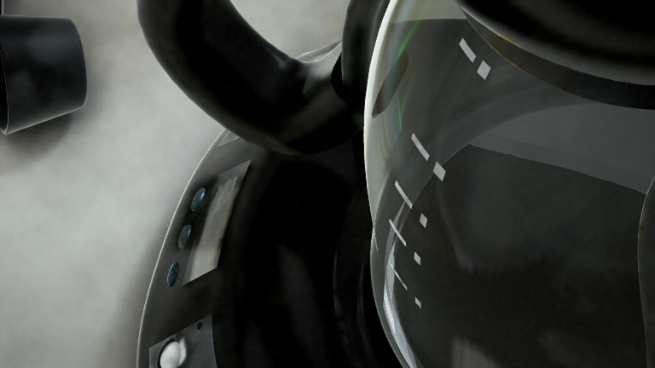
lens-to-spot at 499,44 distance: 47.0 centimeters.
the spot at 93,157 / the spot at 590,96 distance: 24.4 centimeters.
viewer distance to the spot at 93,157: 67.4 centimeters.
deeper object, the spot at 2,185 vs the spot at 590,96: The spot at 2,185.
